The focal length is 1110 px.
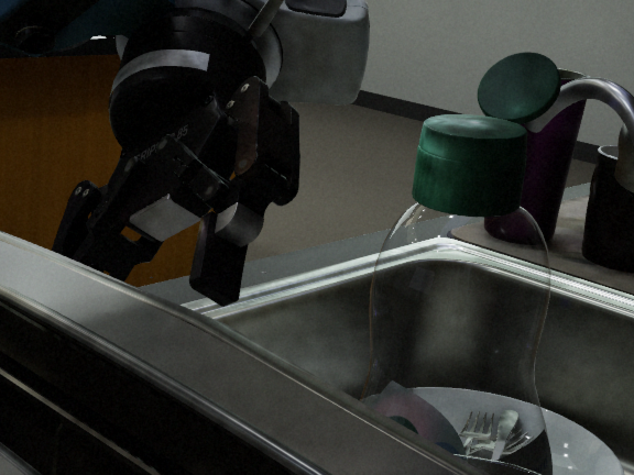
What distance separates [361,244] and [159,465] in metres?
0.821

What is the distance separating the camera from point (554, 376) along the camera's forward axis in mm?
939

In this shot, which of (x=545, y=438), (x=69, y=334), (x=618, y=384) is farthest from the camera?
(x=618, y=384)

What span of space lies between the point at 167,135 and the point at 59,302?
0.318 m

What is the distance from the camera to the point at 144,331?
19.7cm

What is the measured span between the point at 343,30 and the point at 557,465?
18.49 inches

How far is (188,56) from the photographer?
0.528 meters

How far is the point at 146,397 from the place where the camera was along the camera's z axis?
18.1cm

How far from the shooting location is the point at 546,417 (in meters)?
0.927

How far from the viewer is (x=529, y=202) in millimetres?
1026

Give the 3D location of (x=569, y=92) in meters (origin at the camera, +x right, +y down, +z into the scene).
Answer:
(0.103, -0.059, 0.457)

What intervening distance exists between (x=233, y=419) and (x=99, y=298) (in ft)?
0.174

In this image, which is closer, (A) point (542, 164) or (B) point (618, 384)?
(B) point (618, 384)

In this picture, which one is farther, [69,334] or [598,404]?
[598,404]

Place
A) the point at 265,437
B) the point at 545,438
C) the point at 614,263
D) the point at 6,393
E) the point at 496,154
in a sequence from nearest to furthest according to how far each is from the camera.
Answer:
the point at 265,437, the point at 6,393, the point at 496,154, the point at 545,438, the point at 614,263

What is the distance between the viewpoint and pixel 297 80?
1.946 ft

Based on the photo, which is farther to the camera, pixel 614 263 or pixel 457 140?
pixel 614 263

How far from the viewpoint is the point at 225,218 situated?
1.523 ft

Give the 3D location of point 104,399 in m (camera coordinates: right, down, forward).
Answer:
(-0.036, 0.028, 0.190)

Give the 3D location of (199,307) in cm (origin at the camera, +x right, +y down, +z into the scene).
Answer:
(-8.4, 5.0, 79.4)

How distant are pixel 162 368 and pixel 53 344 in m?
0.027

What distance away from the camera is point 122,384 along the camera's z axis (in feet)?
0.609

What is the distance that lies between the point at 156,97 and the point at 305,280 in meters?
0.369
